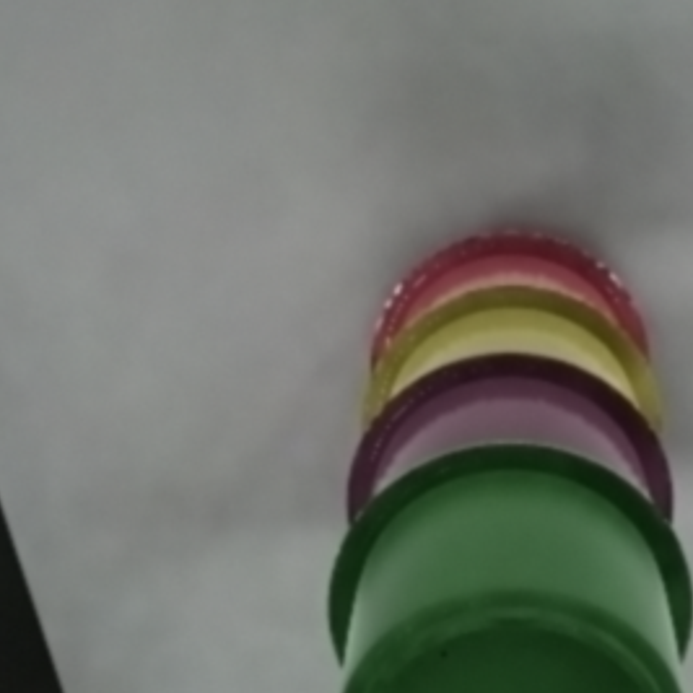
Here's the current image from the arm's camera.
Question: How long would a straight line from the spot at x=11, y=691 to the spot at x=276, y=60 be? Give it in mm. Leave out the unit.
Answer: 930

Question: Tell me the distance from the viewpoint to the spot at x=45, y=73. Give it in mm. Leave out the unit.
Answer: 280

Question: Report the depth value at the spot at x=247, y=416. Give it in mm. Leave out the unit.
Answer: 299

